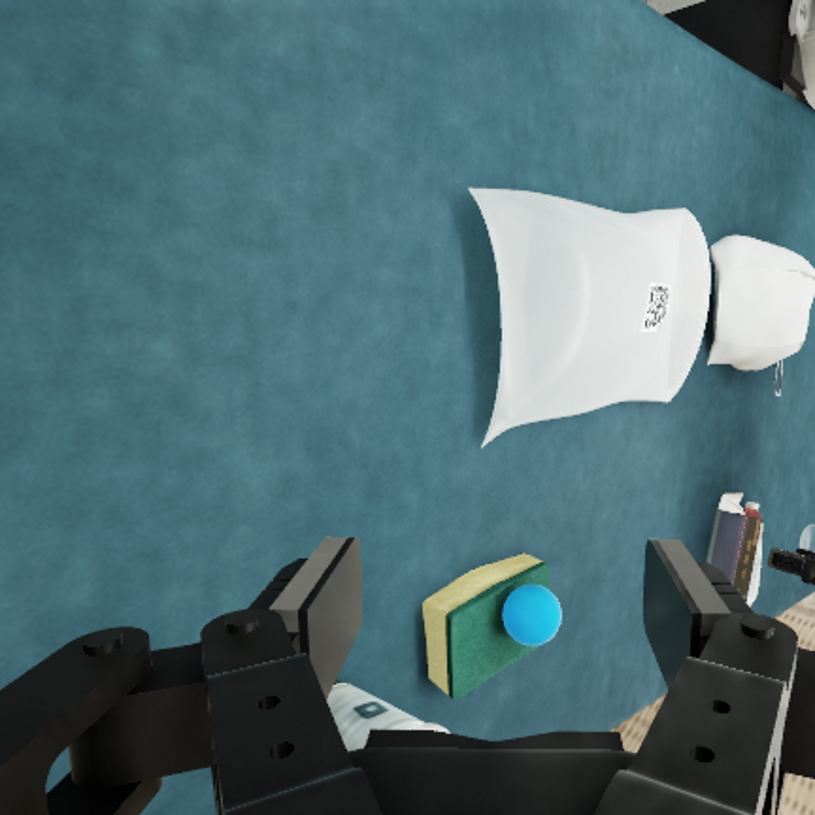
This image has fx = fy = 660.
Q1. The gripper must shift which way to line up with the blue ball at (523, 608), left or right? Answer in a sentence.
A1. Aligning the TCP with the blue ball at (523, 608) requires a shift to the right.

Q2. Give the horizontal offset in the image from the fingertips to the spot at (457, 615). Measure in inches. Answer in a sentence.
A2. For the fingers to line up with the spot at (457, 615), the hand should shift 1.5 inches to the left.

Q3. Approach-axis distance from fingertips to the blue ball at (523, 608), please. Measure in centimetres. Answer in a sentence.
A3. Along where the gripper points, the separation between its tips and the blue ball at (523, 608) is 31.6 centimetres.

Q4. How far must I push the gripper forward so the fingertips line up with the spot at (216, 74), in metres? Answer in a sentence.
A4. The forward distance from the fingertips along the gripper's pointing direction to the spot at (216, 74) is 0.231 metres.

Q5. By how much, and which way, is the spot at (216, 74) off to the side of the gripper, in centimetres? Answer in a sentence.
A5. Lining my fingers up with the spot at (216, 74) takes a sideways move of 15.3 centimetres to the left.

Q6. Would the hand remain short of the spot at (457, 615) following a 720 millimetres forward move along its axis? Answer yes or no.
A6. No.

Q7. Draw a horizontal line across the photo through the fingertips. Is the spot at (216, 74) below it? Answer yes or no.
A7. No.

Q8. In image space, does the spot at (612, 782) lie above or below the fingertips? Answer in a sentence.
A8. The spot at (612, 782) appears below the fingertips in the picture.

